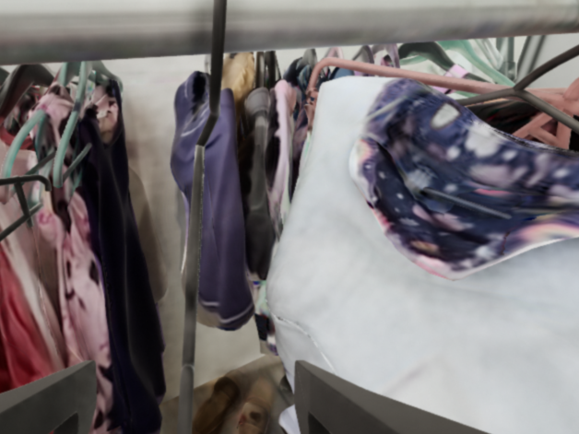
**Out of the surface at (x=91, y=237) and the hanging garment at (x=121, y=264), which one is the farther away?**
The hanging garment at (x=121, y=264) is deeper.

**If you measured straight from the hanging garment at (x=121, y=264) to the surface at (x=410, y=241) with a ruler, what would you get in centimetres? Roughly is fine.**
37 cm

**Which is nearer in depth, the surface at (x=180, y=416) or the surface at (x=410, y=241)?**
I'd say the surface at (x=180, y=416).

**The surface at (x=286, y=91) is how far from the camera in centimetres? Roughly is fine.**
Somewhere near 44 cm.

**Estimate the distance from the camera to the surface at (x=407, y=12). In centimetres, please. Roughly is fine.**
16 cm, roughly.

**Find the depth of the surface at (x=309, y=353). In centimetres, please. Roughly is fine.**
The surface at (x=309, y=353) sits about 43 cm away.

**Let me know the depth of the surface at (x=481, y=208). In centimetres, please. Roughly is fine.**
Depth: 28 cm.

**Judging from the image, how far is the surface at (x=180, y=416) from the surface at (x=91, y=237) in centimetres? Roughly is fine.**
36 cm or so.

